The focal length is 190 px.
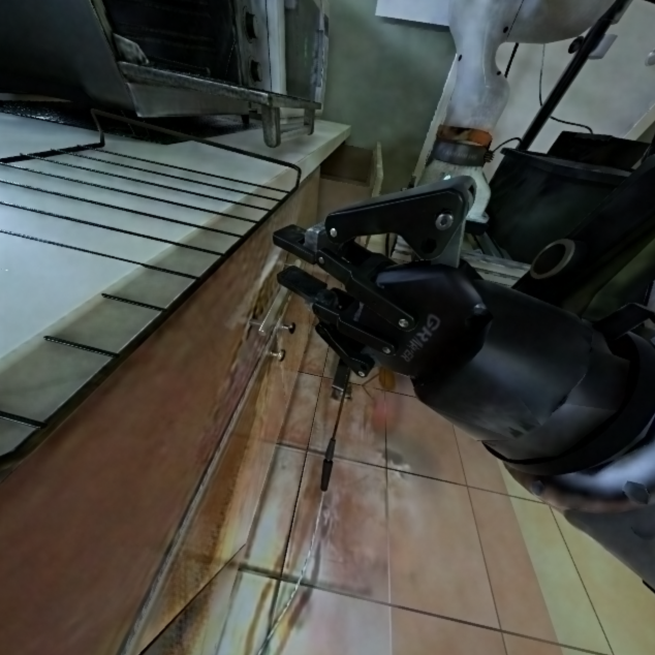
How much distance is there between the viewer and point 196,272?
154 mm

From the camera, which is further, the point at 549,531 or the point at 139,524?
the point at 549,531

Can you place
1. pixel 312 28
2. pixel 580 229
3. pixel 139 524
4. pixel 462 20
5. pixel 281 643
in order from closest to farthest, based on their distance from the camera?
pixel 580 229, pixel 139 524, pixel 462 20, pixel 281 643, pixel 312 28

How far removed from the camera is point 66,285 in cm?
9.7

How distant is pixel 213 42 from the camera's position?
1.378ft

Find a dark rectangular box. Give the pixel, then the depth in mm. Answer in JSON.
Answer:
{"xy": [571, 149], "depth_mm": 454}

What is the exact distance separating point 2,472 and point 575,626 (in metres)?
1.432

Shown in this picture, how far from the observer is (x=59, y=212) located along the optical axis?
13.9 centimetres

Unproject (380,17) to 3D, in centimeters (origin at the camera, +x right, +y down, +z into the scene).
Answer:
(21.6, -126.4, 78.4)

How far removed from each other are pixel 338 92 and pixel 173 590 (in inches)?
64.99

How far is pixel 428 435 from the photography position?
0.950m

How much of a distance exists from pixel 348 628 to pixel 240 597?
339 millimetres

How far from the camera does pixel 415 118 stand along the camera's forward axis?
967 millimetres

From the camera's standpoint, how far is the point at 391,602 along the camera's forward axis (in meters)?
0.613

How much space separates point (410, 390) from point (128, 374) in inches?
46.92

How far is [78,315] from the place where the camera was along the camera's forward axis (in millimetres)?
88

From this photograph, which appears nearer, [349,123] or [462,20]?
[462,20]

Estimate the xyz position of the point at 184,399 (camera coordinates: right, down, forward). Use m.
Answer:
(-0.130, 0.065, 0.175)
